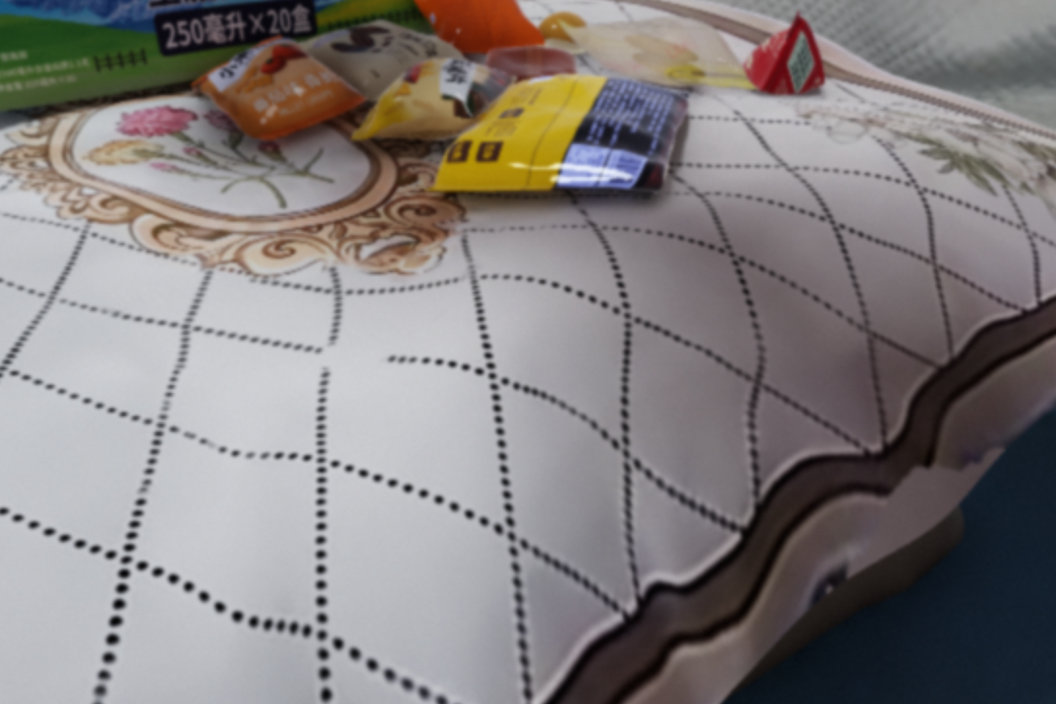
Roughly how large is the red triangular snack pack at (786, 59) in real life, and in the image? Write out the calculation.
Actual size ≈ 4.5 cm
Opposite edges: (768, 39), (813, 89)
Size in pixels = √((813 - 768)² + (89 - 39)²) = 67 px
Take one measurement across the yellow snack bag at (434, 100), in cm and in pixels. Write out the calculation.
Actual size ≈ 4.9 cm
Opposite edges: (434, 58), (434, 140)
Size in pixels = 140 - 58 = 82 px
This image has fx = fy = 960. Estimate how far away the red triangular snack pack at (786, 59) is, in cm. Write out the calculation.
Depth = focal length · actual size / size in pixels = 960 · 4.5 / 67 = 64.5 cm
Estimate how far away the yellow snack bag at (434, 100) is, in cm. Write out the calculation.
Depth = focal length · actual size / size in pixels = 960 · 4.9 / 82 = 57.4 cm
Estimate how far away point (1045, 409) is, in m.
0.43
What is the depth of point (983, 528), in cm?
67.9
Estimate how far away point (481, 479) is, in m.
0.30
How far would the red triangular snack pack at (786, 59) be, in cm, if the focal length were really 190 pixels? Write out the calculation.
Depth = focal length · actual size / size in pixels = 190 · 4.5 / 67 = 12.8 cm
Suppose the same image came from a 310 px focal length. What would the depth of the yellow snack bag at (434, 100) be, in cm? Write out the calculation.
Depth = focal length · actual size / size in pixels = 310 · 4.9 / 82 = 18.5 cm
